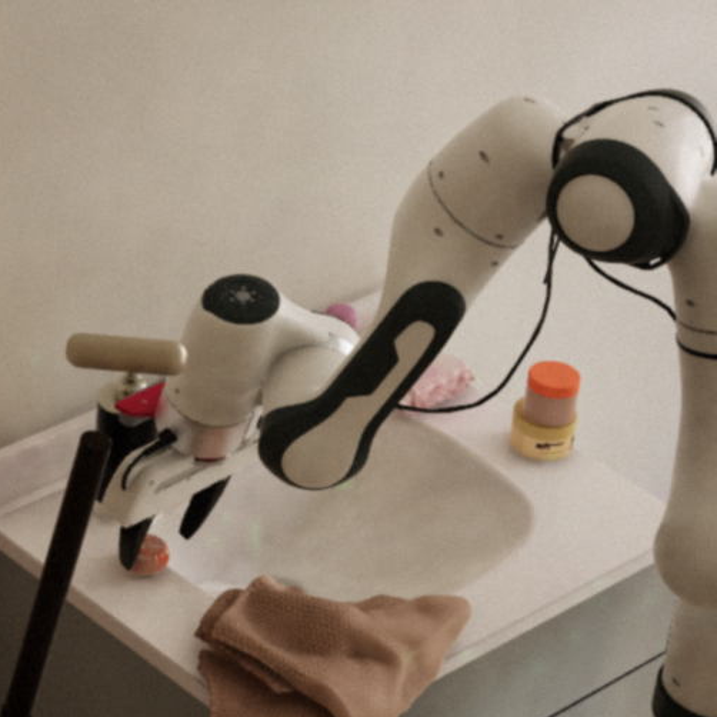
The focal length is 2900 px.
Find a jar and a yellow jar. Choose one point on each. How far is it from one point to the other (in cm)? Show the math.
Jar: at (556, 409), depth: about 309.2 cm
Yellow jar: at (544, 447), depth: about 311.6 cm
Offset in the image plane: about 4.2 cm
Depth offset = 311.6 - 309.2 = 2.4 cm
Total distance = sqrt(offset in the image plane^2 + depth offset^2) = sqrt(4.2^2 + 2.4^2) = 4.8 cm
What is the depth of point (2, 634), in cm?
300.6
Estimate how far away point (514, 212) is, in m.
2.511
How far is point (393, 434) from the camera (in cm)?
318.4
